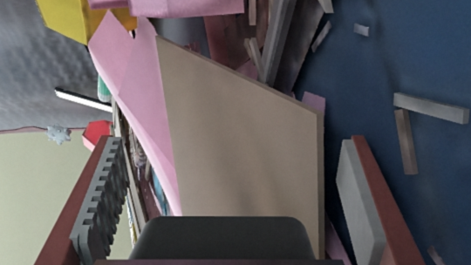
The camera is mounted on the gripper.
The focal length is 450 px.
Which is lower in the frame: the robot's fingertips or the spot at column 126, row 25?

the robot's fingertips

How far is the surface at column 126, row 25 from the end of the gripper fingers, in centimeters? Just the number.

40.0

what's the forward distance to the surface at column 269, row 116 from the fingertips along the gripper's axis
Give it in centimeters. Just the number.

2.5

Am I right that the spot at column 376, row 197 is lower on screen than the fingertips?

yes

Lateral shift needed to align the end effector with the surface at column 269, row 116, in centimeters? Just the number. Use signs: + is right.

+1.3

